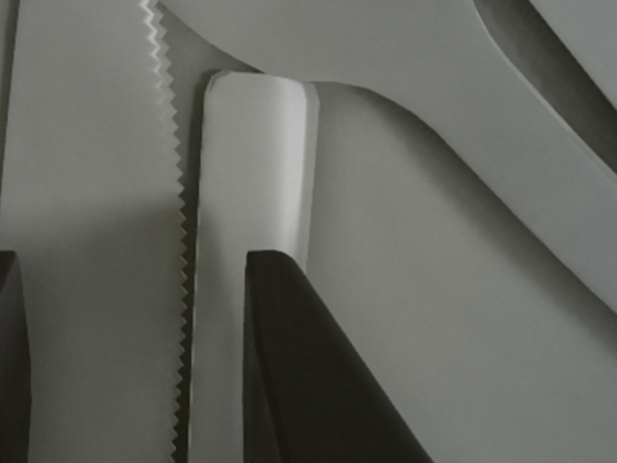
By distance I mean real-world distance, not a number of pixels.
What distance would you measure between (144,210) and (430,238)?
0.99 inches

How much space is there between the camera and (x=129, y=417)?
116 mm

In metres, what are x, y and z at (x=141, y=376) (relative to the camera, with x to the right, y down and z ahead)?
(-0.014, 0.012, 0.115)

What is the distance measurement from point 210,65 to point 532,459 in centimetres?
4.6

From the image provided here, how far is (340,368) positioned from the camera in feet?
0.249

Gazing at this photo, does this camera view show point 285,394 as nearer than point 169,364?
Yes

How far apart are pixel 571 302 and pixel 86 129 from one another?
0.148ft

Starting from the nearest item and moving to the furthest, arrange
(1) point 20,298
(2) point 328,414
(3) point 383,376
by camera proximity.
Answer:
(2) point 328,414 < (1) point 20,298 < (3) point 383,376

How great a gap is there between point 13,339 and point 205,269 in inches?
0.90

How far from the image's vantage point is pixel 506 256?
0.118m

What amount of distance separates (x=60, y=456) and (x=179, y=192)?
2.6 centimetres

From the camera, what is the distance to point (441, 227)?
117mm

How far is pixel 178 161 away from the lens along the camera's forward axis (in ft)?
0.364

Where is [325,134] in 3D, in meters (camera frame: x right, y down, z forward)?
(0.001, -0.008, 0.115)

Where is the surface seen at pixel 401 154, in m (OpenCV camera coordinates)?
(0.008, -0.007, 0.116)

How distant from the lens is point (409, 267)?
0.118 meters

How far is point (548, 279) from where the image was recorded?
0.119 m

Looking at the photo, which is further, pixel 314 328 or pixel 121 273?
pixel 121 273

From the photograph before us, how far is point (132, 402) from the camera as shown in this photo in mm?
115

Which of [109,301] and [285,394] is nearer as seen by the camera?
[285,394]

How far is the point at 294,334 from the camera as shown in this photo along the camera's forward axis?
3.16 inches

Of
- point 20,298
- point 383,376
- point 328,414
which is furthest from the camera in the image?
point 383,376
